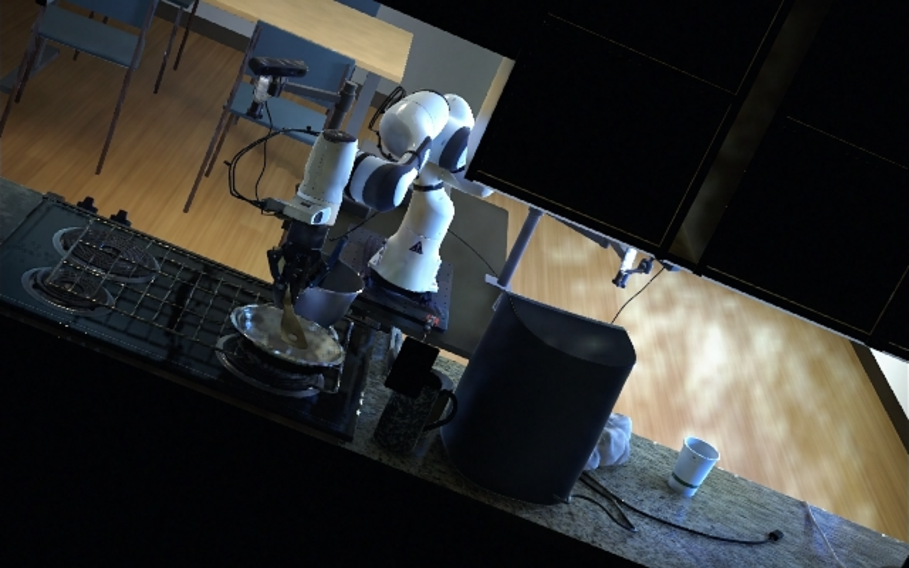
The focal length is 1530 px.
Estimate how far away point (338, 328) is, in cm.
337.8
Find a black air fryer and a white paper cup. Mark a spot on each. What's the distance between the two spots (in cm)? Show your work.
Black air fryer: pixel (534, 450), depth: about 295.3 cm
White paper cup: pixel (690, 453), depth: about 332.8 cm
Difference across the image: about 36.4 cm
Depth difference = 332.8 - 295.3 = 37.5 cm
Straight-line distance = sqrt(difference across the image^2 + depth difference^2) = sqrt(36.4^2 + 37.5^2) = 52.3 cm
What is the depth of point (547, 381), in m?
2.898
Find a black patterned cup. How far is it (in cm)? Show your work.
Pixel: (404, 429)
Edge pixels: (376, 442), (442, 389)
Size in pixels = sqrt((442 - 376)^2 + (442 - 389)^2) = 85 px
Real size: about 16.7 cm
Depth = focal length * real size / size in pixels = 1530 * 16.7 / 85 = 300.6 cm
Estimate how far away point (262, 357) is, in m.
2.942
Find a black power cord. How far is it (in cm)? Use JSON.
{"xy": [777, 536], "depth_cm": 333.8}
